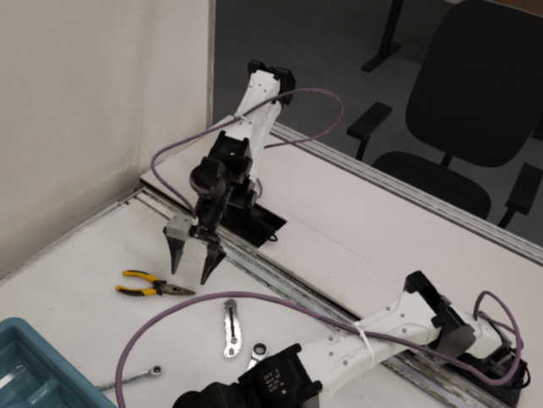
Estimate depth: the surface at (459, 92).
68.4 inches
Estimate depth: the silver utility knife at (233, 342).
35.7 inches
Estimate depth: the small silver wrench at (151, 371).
33.5 inches
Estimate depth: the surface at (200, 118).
54.4 inches
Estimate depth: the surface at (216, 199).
34.8 inches
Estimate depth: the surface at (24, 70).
32.7 inches
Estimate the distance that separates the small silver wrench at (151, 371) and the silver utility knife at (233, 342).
6.4 inches
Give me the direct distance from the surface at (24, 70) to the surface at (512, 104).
61.3 inches
